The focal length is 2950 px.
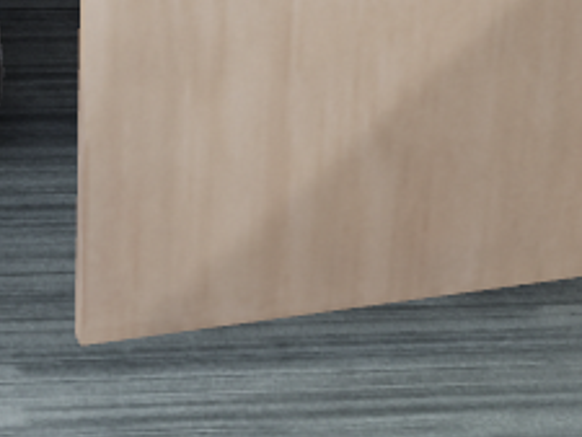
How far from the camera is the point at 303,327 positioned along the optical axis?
89.84 inches

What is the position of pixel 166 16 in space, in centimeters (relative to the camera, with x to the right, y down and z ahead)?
(-8.6, -13.9, 203.6)

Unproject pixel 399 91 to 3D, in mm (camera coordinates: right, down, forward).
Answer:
(79, -92, 2131)

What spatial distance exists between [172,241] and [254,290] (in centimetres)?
8.4

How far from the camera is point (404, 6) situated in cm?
209.5

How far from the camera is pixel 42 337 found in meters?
2.250

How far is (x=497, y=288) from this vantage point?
234.5 cm

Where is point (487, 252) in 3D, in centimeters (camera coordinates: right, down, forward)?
(14.9, 2.5, 223.3)

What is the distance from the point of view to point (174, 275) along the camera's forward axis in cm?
215.0

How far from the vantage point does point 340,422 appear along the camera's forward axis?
217.4cm

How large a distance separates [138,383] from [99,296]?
3.83 inches

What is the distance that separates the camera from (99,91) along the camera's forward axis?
2.049 m

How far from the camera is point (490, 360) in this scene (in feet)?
7.399

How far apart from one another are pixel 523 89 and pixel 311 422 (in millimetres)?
291

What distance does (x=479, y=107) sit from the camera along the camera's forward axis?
2.161 metres
